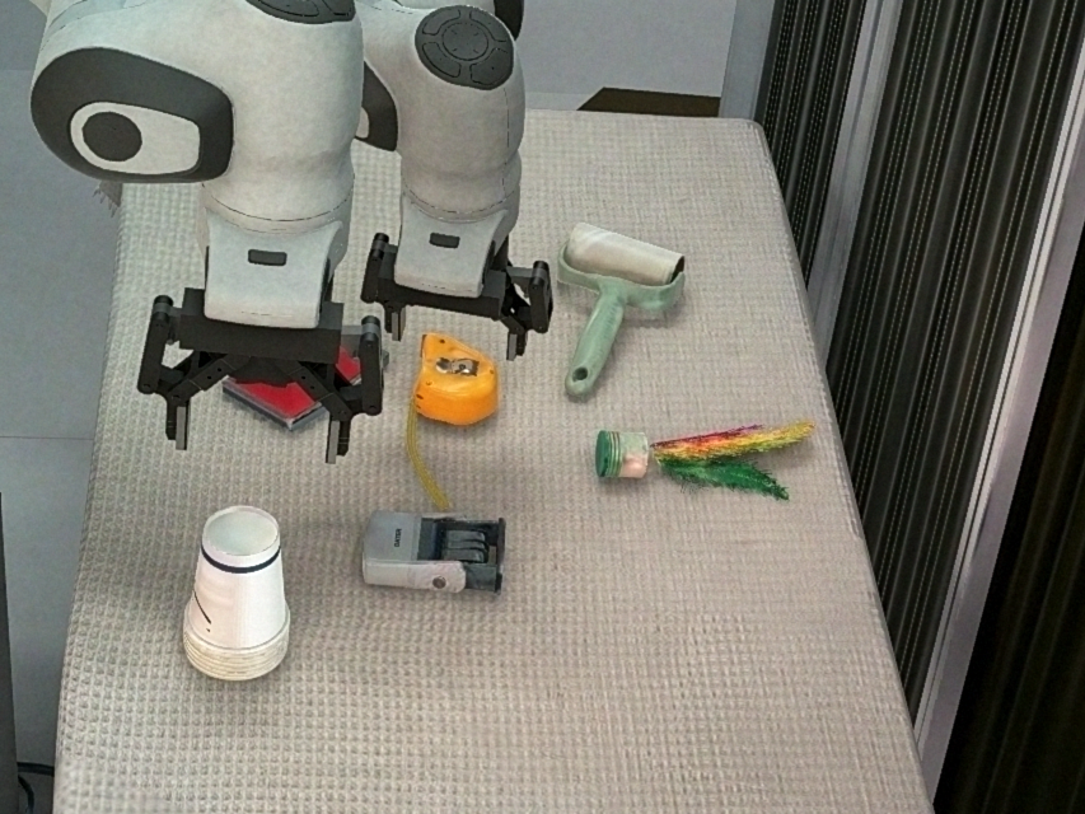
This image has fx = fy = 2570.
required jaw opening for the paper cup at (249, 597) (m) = 0.06
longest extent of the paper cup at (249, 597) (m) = 0.10
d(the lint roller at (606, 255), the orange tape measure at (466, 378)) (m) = 0.22
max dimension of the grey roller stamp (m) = 0.11
